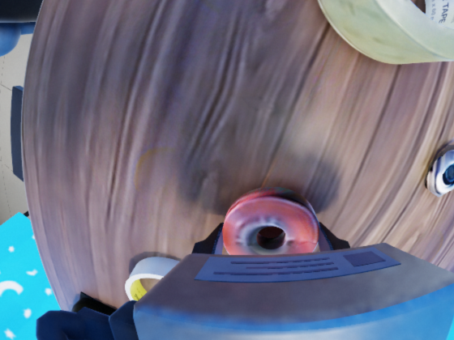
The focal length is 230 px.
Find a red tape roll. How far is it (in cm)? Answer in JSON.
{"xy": [253, 218], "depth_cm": 14.5}
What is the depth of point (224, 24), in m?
0.139
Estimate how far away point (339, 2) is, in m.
0.106
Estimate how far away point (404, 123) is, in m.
0.156
